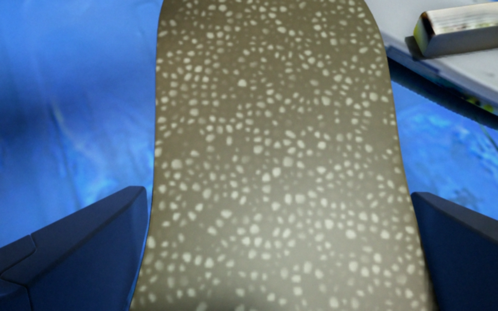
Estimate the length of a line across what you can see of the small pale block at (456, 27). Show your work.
True size ≈ 1.8 cm
Edge pixels: (453, 6), (460, 53)
Size in pixels = √((460 - 453)² + (53 - 6)²) = 48 px
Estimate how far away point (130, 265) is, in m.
0.094
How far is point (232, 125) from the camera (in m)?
0.109
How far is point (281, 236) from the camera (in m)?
0.098
